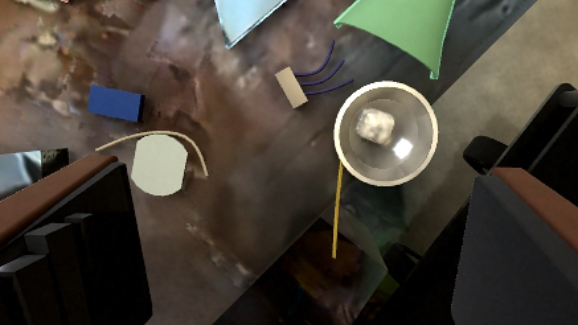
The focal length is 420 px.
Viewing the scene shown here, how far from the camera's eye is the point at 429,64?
0.143 meters

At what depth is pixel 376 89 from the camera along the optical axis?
0.486 ft

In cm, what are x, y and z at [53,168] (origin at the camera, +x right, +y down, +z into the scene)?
(-8.4, 0.3, 16.1)

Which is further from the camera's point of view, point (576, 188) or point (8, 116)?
point (576, 188)

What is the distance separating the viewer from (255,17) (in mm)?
156

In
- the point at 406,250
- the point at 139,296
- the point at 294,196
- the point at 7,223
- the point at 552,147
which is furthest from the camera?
the point at 406,250

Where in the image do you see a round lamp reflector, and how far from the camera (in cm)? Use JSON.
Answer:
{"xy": [384, 135], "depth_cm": 15.2}

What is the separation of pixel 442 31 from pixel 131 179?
0.129 m

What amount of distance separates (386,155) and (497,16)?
67mm

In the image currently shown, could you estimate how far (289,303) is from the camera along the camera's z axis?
0.591 metres

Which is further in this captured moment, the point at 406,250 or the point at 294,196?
the point at 406,250

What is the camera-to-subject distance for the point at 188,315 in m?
0.173

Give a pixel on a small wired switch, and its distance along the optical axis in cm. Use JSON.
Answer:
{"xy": [287, 87], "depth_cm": 15.6}

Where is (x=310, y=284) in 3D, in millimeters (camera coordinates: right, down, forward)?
(31, 174, 586)

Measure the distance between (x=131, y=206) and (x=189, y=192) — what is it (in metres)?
0.106

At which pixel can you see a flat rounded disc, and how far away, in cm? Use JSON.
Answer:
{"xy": [151, 176], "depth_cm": 16.6}

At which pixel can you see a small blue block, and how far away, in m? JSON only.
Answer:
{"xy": [105, 106], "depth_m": 0.163}

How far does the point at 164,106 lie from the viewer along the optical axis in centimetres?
16.6

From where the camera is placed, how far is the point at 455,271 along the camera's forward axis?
47.5 cm

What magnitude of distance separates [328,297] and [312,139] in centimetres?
47.0

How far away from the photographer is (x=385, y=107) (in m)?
0.156

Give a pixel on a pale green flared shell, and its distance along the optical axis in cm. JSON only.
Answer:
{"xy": [398, 12], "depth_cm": 14.1}
